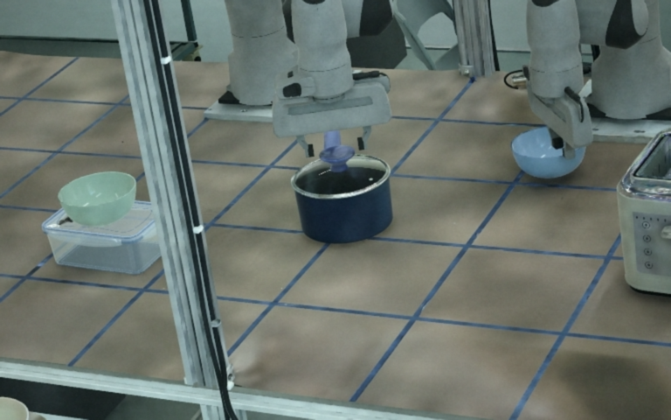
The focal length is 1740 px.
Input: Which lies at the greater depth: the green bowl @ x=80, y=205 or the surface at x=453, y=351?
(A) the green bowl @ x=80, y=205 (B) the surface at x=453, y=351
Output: A
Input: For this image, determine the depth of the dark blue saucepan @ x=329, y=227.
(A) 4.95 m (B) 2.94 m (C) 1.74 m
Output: B
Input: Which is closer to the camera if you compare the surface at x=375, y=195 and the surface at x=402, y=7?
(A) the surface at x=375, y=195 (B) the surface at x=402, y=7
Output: A
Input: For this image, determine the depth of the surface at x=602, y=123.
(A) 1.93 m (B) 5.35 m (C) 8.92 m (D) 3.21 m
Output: D
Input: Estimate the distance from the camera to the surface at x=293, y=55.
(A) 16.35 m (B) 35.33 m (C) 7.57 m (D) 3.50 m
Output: D
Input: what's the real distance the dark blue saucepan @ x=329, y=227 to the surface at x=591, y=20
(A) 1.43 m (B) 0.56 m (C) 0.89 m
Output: B
